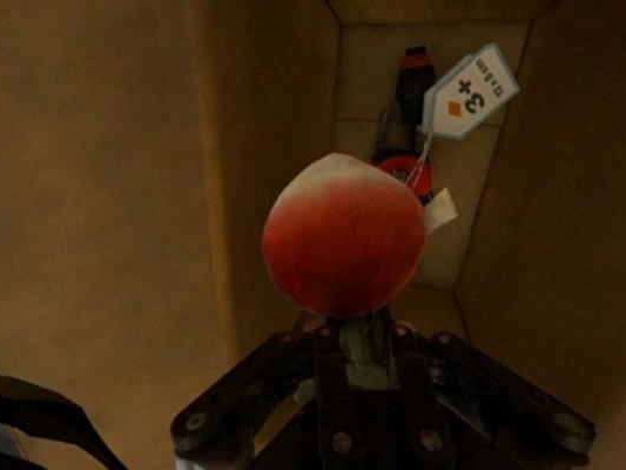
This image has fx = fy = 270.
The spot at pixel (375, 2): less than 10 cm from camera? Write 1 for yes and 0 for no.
0

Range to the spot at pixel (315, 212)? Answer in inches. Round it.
5 in

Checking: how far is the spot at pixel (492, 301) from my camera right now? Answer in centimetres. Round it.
26 cm

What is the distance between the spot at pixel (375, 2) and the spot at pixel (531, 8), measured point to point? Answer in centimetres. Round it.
14 cm

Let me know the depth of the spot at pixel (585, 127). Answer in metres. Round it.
0.16 m

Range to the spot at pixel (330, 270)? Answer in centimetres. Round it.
12 cm

